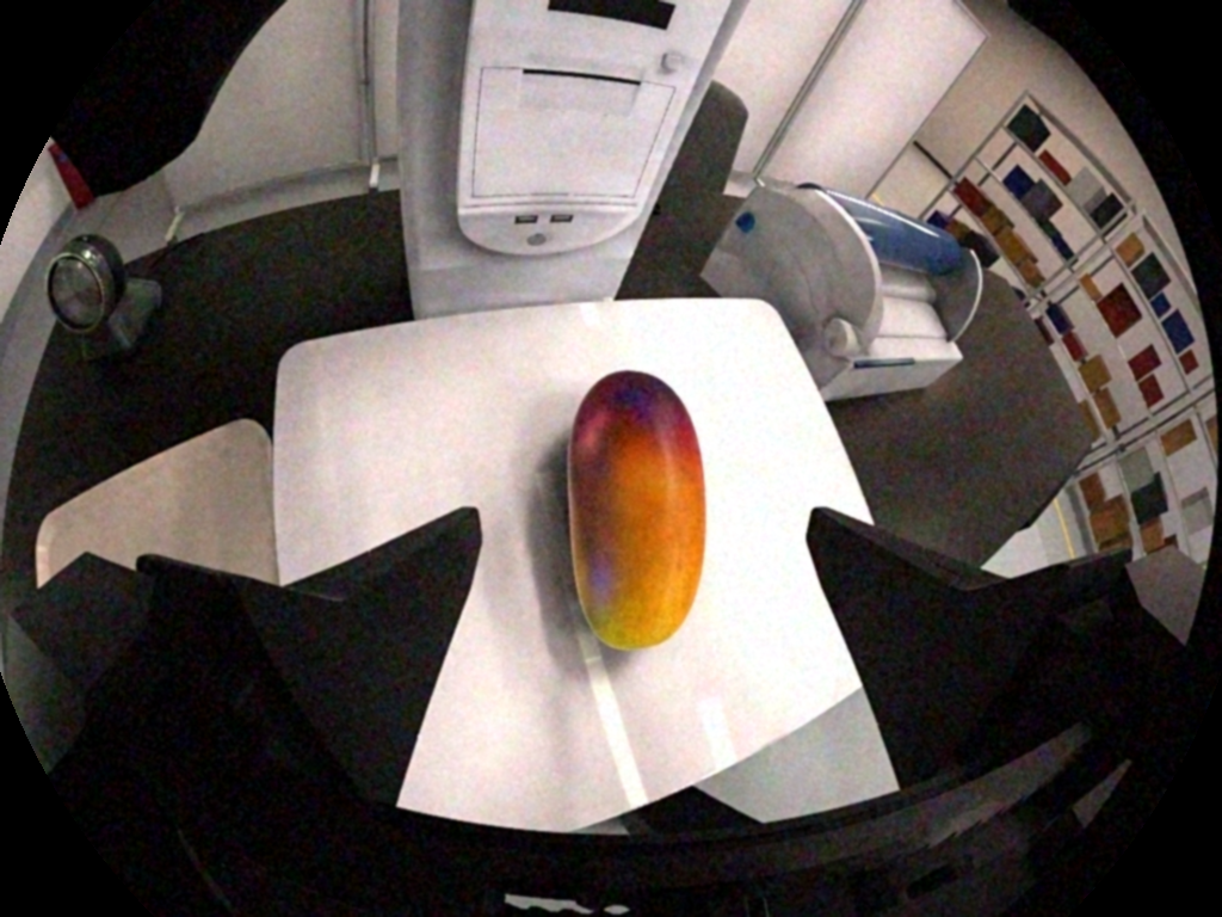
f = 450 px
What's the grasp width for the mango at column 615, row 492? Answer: 59 millimeters
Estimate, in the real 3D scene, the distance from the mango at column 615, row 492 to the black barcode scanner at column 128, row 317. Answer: 504 millimeters
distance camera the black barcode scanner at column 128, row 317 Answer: 235 millimeters
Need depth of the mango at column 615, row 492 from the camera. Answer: 179 millimeters
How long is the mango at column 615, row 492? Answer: 123 millimeters
